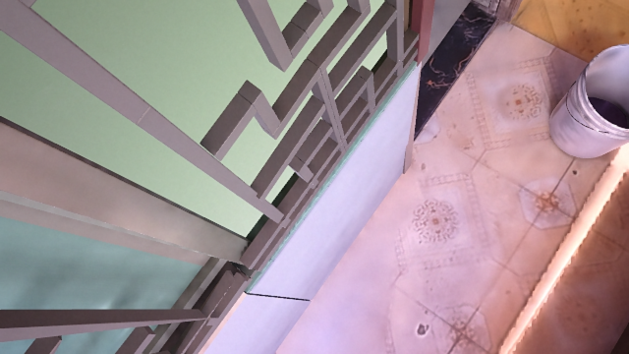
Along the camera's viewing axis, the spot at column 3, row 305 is 49.3 cm out.
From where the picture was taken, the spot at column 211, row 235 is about 71.5 cm away.
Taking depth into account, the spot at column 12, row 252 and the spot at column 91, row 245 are 10.7 cm apart.
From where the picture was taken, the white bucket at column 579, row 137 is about 166.8 cm away.
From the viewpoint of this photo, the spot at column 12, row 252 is 46.0 cm away.
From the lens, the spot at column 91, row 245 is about 56.3 cm away.
